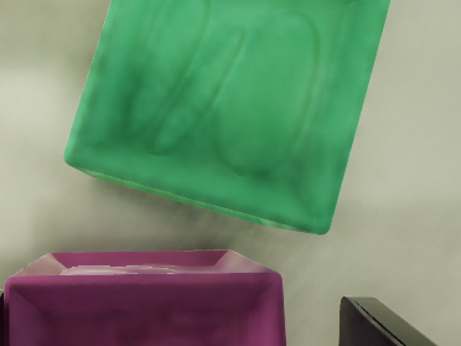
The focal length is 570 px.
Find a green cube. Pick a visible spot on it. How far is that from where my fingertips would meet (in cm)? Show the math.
Where the fingertips would meet: pixel (175, 334), depth ≈ 12.3 cm
Green cube: pixel (239, 39), depth ≈ 11.6 cm
Forward = object depth - fingertip depth = 11.6 - 12.3 = -0.7 cm
Right of the fingertips ≈ 1.3 cm
Down from the fingertips ≈ -6.2 cm
Straight-line distance = sqrt(forward^2 + right^2 + down^2) = sqrt((-0.7)^2 + 1.3^2 + (-6.2)^2) = 6.4 cm
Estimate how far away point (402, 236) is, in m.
0.166
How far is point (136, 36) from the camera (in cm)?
11.6
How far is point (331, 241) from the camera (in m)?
0.166
